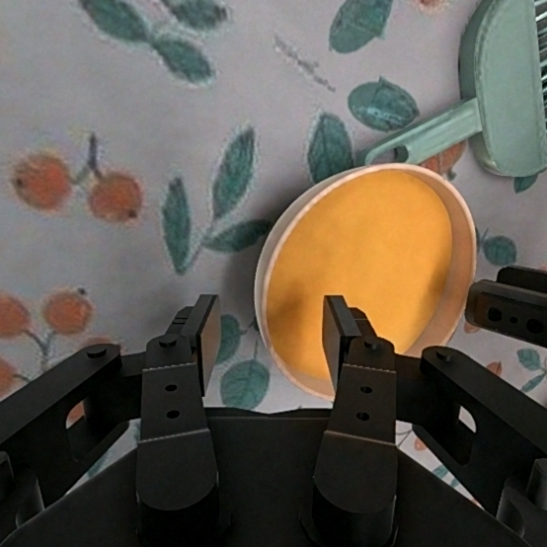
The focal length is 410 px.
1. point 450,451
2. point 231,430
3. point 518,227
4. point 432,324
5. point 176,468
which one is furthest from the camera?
point 518,227

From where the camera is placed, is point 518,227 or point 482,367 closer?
point 482,367

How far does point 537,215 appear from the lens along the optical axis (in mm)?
300

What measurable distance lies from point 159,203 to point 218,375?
0.345 ft

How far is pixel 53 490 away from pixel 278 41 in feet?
0.648

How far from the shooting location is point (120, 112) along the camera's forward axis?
178 millimetres

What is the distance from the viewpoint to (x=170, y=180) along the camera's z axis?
19.5cm

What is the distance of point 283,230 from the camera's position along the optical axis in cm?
16.5

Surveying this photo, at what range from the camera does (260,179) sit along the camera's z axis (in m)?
0.212

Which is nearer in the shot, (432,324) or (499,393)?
(499,393)

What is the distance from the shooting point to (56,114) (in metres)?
0.170

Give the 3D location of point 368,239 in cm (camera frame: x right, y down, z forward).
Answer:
(4.6, -1.6, 19.6)

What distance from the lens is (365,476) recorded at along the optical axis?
61 millimetres

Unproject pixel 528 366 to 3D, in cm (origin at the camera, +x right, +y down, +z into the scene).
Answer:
(21.9, 8.0, 35.4)

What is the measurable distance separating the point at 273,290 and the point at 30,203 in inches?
4.43

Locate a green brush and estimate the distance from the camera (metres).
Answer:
[506, 28], 0.227 metres

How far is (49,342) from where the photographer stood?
0.196m

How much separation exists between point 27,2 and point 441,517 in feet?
0.682
